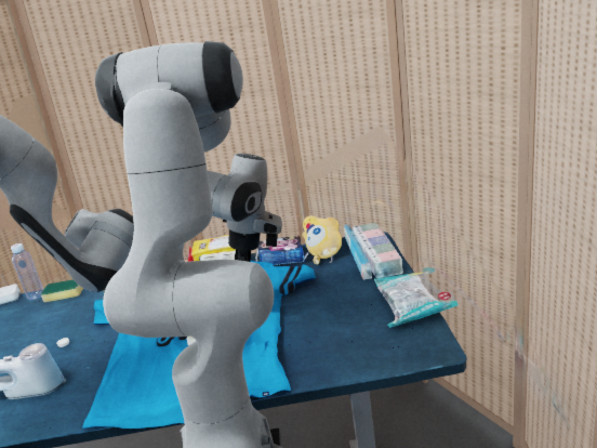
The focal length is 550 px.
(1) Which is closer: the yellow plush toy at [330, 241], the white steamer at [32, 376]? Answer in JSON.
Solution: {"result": "white steamer"}
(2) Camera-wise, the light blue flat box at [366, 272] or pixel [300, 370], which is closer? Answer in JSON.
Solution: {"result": "pixel [300, 370]"}
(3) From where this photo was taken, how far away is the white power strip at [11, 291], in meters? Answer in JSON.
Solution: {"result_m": 1.68}
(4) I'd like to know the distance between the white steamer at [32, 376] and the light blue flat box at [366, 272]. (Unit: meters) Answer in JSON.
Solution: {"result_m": 0.84}
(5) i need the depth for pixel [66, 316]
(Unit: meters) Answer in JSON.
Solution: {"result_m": 1.54}
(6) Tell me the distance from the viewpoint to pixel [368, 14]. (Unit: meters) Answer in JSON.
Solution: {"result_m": 1.78}
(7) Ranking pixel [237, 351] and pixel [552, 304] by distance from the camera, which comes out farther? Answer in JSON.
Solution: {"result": "pixel [552, 304]"}
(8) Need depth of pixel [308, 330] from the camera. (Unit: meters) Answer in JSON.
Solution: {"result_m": 1.30}
